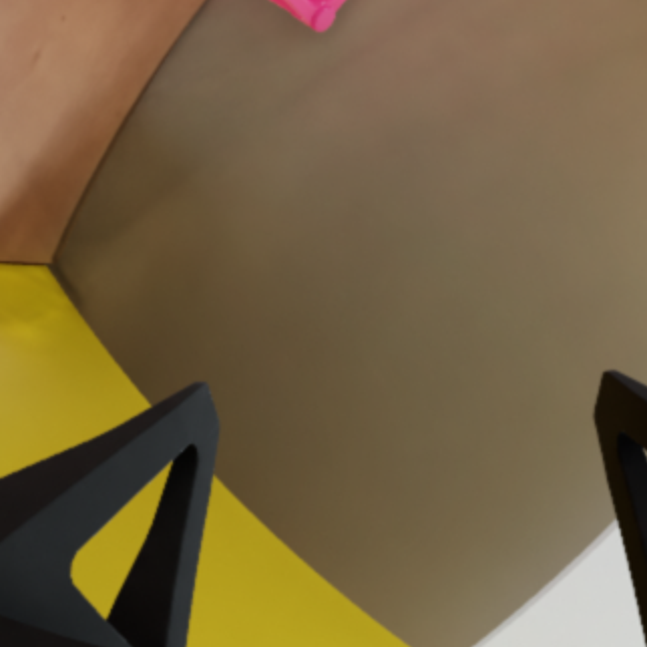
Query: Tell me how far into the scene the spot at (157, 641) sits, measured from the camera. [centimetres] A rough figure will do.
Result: ~9cm
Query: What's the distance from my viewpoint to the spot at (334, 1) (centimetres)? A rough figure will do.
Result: ~47cm
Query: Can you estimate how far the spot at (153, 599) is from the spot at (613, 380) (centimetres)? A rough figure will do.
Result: ~11cm
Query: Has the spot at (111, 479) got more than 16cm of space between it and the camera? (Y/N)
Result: N
